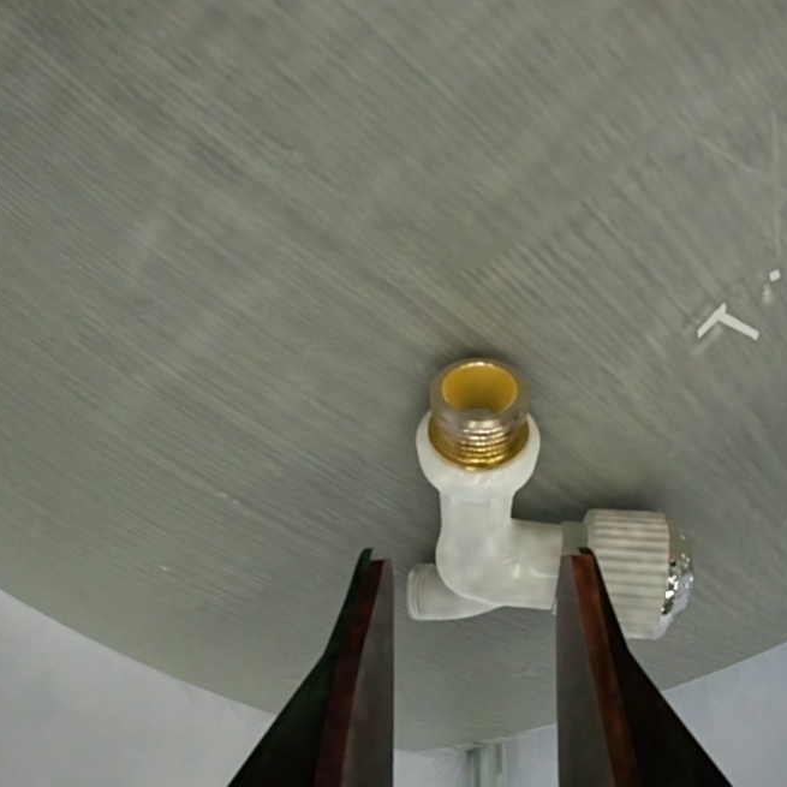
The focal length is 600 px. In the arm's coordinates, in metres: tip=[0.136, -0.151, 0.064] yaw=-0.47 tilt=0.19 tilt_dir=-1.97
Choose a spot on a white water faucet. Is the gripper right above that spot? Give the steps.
White water faucet: at (477, 481)
Going straight down, the gripper lands at: (479, 521)
Offset right in the picture ≈ -0.001 m
Offset up in the picture ≈ 0.021 m
Picture right, in the arm's axes = (cos(yaw), sin(yaw)) = (cos(-0.47), sin(-0.47)) = (0.892, -0.453)
Picture up, in the arm's axes = (-sin(yaw), cos(yaw)) = (0.453, 0.892)
Move = offset right × picture right + offset up × picture up = -0.001 × (0.892, -0.453) + 0.021 × (0.453, 0.892) = (0.009, 0.019) m
New position = tip + move = (0.136, -0.151) + (0.009, 0.019) = (0.145, -0.132) m
Distance to move = √(0.009² + 0.019²) = 0.021 m
Lined up (within 0.02 m)? 0.021 ≥ 0.02, so no
